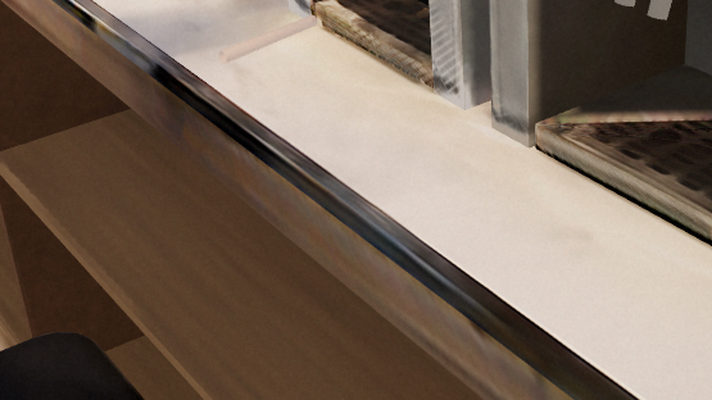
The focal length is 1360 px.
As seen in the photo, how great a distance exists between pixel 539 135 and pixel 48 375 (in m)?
0.943

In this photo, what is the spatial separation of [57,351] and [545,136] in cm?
97.4

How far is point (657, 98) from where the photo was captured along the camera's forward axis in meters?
1.153

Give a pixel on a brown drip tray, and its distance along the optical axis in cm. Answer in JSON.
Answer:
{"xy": [404, 10], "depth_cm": 135.9}

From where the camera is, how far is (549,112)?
1141mm

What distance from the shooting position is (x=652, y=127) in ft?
3.638

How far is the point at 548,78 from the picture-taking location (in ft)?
3.689

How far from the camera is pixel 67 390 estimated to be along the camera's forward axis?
179.5cm

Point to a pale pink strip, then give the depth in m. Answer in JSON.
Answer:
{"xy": [299, 27], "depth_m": 1.383}

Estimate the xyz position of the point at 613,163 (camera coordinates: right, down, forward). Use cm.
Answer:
(20.2, -2.9, 106.3)

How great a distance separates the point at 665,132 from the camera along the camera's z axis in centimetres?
110.0

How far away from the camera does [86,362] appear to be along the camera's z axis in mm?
1845

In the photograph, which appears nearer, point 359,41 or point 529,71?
point 529,71

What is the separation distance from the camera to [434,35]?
3.979 feet

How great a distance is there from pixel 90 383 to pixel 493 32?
0.903 m

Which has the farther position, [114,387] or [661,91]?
[114,387]

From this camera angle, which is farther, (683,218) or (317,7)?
(317,7)

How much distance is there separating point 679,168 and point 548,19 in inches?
6.36

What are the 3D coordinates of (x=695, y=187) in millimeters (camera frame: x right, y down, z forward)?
(256, -9, 1022)
